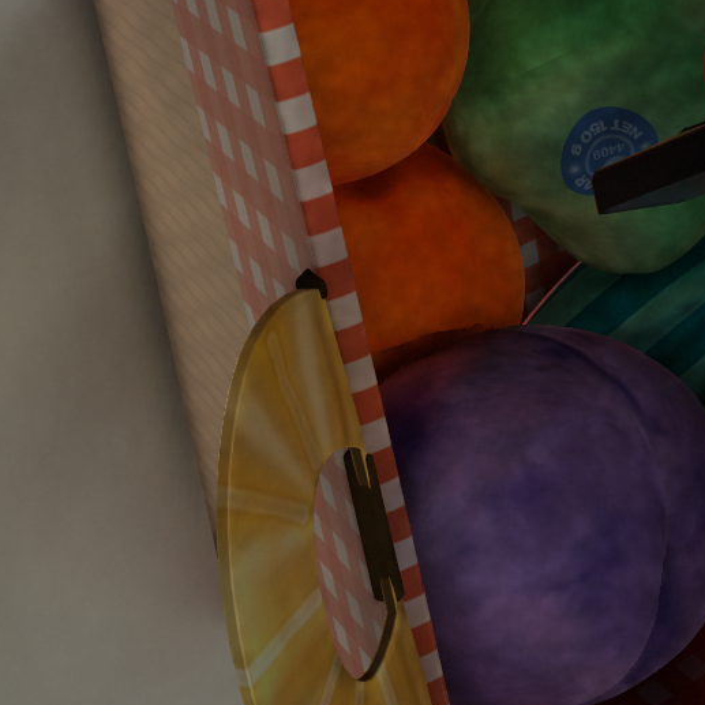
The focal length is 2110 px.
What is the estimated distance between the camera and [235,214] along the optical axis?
31.3cm

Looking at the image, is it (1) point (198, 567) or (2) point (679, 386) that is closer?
(2) point (679, 386)

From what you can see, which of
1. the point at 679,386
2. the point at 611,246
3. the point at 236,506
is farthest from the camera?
the point at 611,246

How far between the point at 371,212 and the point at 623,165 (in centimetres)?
5.8

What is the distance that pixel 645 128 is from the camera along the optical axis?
364mm

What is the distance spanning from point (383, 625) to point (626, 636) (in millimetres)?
60

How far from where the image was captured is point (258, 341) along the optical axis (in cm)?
26.4

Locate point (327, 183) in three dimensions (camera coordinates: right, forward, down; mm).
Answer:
(-3, 275, -22)

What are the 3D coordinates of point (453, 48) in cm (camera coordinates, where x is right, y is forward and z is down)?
(1.6, 34.4, -5.0)

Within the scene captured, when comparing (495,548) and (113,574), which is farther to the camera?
(113,574)

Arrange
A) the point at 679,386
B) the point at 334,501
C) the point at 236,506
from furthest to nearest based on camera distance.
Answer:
the point at 679,386 > the point at 334,501 > the point at 236,506

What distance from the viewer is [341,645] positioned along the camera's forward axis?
34.1cm

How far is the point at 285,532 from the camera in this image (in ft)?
0.89

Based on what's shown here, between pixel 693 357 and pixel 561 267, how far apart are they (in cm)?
4.2

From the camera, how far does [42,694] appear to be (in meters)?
0.39

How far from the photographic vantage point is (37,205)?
36.4 centimetres

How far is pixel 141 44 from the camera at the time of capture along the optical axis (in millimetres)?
336

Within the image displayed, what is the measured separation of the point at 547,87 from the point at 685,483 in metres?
0.07

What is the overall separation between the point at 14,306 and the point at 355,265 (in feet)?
0.20

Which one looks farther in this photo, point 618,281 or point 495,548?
point 618,281

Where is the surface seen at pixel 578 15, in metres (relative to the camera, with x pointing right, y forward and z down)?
(0.038, 0.354, -0.056)

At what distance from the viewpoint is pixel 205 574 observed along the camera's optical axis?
1.327ft
